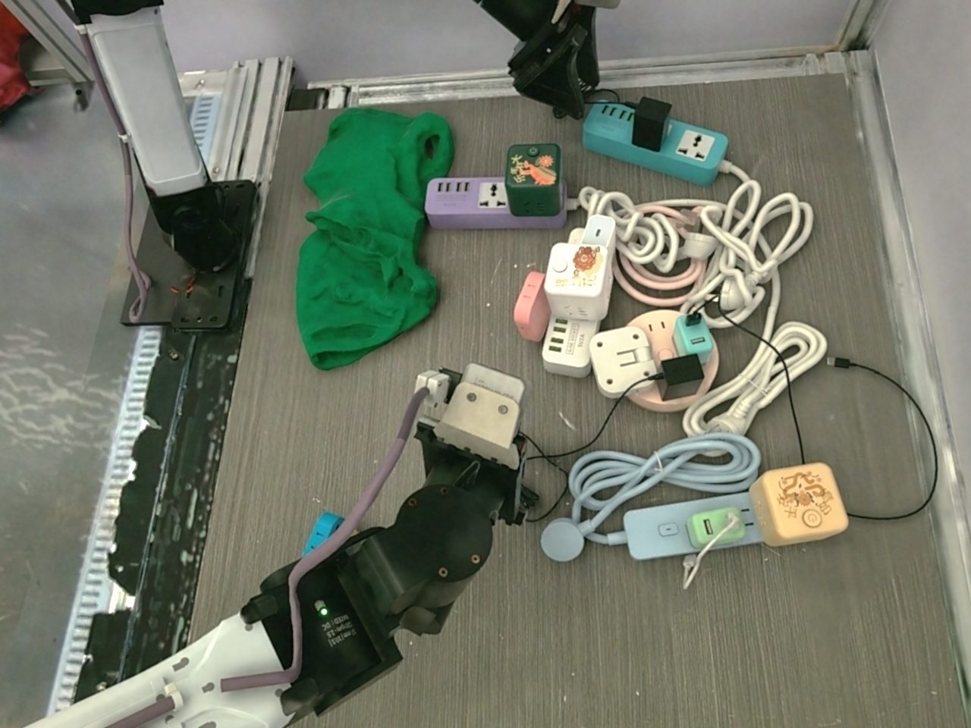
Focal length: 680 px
Input: Width across the yellow-orange cube plug at (784,491), please.
Output: 7.2 cm
Input: What's the 3D distance the turquoise power strip at (683,152) to the yellow-orange cube plug at (784,491)?
Output: 39.7 cm
Input: What's the z-distance of the dark green cube plug at (538,180) from the camera?
Output: 69.7 cm
Input: The turquoise power strip at (683,152) is how far from the camera?
Output: 75.9 cm
Input: Ranking the green cloth at (375,261) and the yellow-orange cube plug at (784,491) by distance from the camera, which comes out farther?
Output: the green cloth
